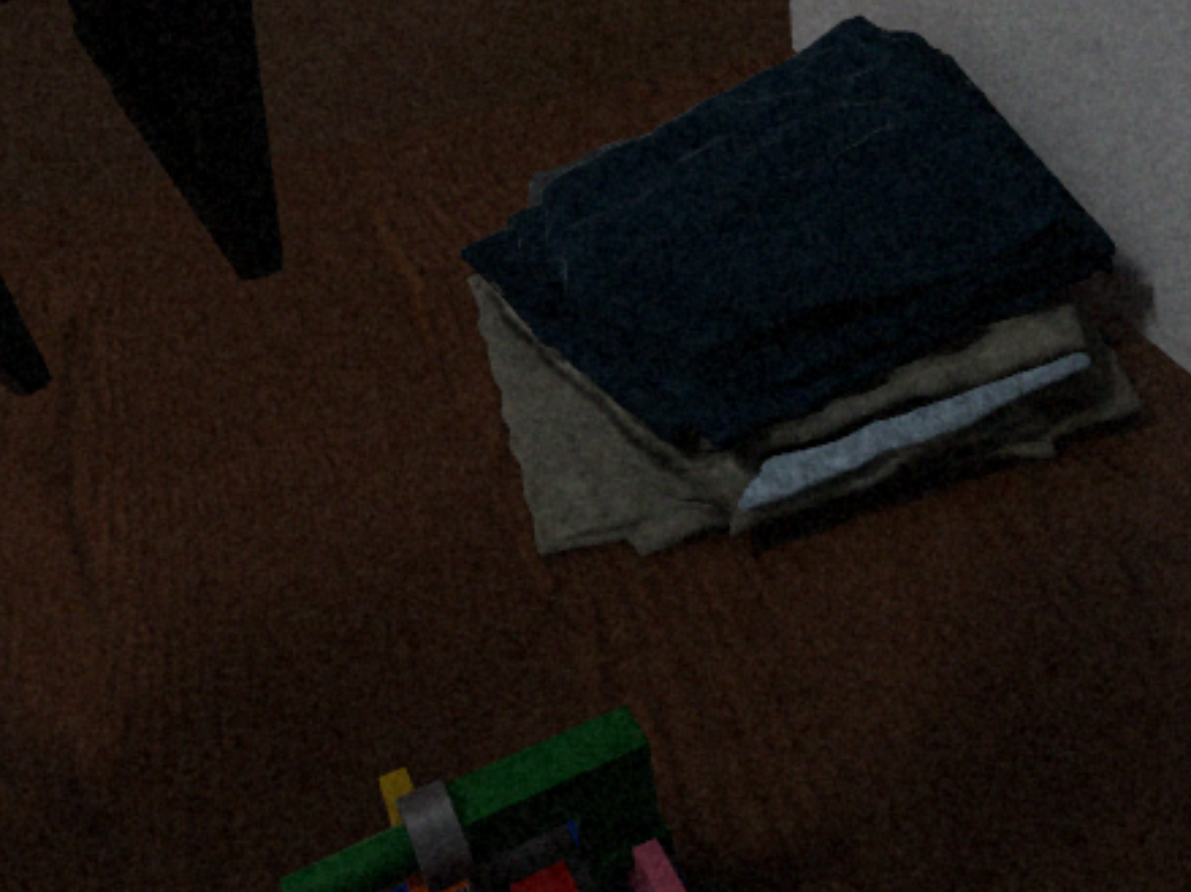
What would you say the width of the dark blue folded clothes seen at (x=655, y=253) is? (in cm)
=> 27.0 centimetres
what's the real distance the grey ring seen at (x=438, y=809) to the dark blue folded clothes seen at (x=655, y=253)
(in cm)
=> 36.8 centimetres
What distance separates the green cylinder from the camera? (in cm)
=> 40.9 centimetres
